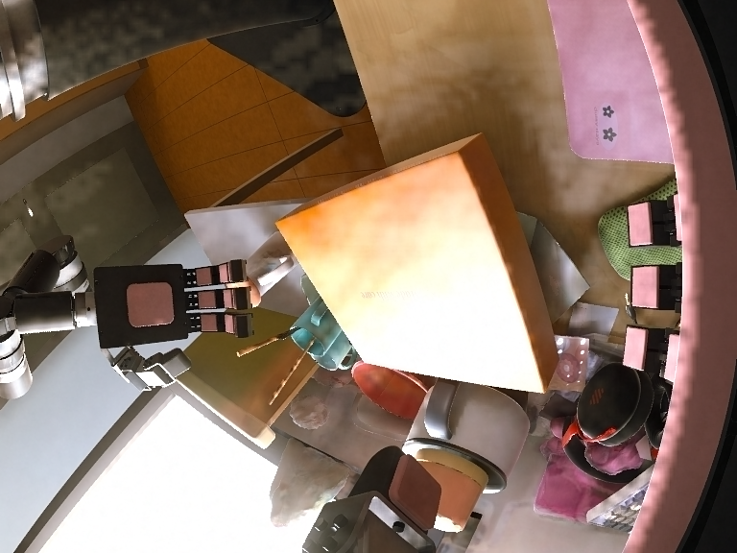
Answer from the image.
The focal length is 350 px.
What is the depth value of the paper slip near <584, 323>? Use a full sentence.
The paper slip near <584, 323> sits 36.0 cm from the camera.

From where the camera is, is the spot at pixel <534, 117> the more distant one compared to the spot at pixel <438, 344>? Answer yes or no.
No

Which is nearer to the camera, would you say: the pale orange box near <405, 234> or the spot at pixel <255, 225>? Use a full sentence.
Of the pale orange box near <405, 234> and the spot at pixel <255, 225>, nearest the camera position is the pale orange box near <405, 234>.

Depth to the spot at pixel <559, 207>, please. Use a full sentence.
The depth at the spot at pixel <559, 207> is 30.2 cm.

